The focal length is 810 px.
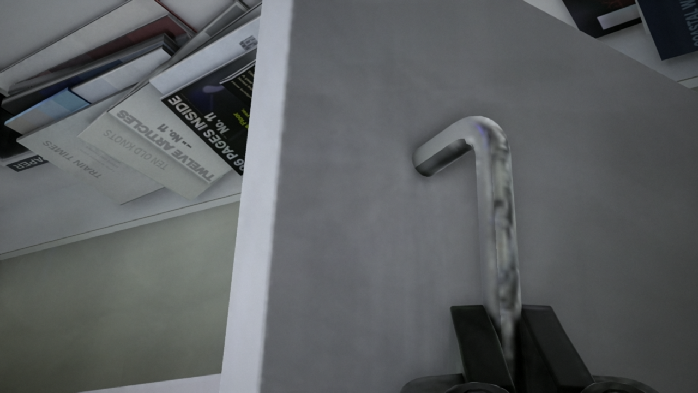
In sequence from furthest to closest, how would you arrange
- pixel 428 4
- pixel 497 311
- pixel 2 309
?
pixel 2 309
pixel 428 4
pixel 497 311

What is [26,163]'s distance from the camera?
133.1 centimetres

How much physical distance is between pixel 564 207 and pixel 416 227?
0.057 m

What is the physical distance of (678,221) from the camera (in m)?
0.260

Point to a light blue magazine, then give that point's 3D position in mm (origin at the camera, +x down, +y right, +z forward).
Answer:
(65, 106), at (-119, -374, 1065)

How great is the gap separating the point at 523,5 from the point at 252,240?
13.3 centimetres

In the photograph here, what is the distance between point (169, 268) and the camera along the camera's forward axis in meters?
1.216

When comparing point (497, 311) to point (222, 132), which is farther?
point (222, 132)

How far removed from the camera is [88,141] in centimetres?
105.7

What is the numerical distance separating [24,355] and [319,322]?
1.256m

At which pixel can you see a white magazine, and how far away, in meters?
(116, 27), 1.009 meters

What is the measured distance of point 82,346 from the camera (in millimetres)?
1236

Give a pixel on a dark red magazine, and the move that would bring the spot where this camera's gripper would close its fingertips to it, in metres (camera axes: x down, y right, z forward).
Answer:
(171, 24), offset (-0.243, -0.249, 0.824)

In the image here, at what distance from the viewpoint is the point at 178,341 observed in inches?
45.02

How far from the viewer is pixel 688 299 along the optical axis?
9.72 inches

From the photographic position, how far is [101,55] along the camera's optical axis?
1.050 metres

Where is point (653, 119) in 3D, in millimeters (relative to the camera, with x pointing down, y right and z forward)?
(-26, 104, 277)

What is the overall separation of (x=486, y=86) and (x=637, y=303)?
7.6 centimetres

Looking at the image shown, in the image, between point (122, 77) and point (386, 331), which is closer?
point (386, 331)

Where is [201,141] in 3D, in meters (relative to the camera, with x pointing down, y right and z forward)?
(-0.075, -0.200, 1.094)
